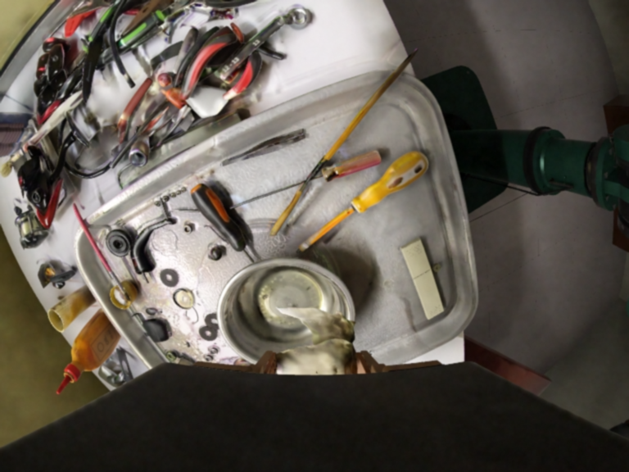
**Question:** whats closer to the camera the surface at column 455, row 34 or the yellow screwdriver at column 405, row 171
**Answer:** yellow screwdriver at column 405, row 171

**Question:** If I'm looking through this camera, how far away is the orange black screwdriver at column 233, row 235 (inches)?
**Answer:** 10

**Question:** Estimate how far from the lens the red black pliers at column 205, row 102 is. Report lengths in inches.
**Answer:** 9

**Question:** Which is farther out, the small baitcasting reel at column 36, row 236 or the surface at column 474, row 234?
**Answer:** surface at column 474, row 234

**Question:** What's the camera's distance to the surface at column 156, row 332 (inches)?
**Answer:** 12

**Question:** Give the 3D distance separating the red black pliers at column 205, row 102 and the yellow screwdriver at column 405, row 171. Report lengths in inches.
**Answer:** 8

